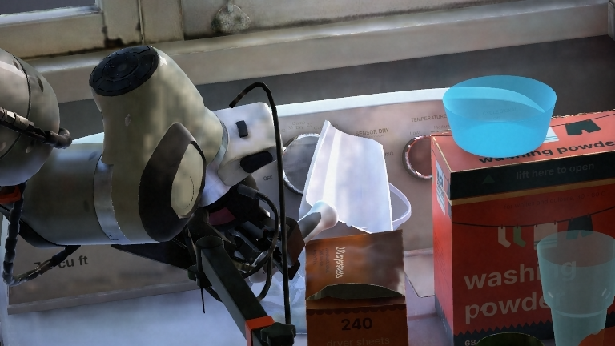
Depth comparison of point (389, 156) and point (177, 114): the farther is point (389, 156).
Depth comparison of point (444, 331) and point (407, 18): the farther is point (407, 18).
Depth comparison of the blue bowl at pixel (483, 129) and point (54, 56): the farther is point (54, 56).
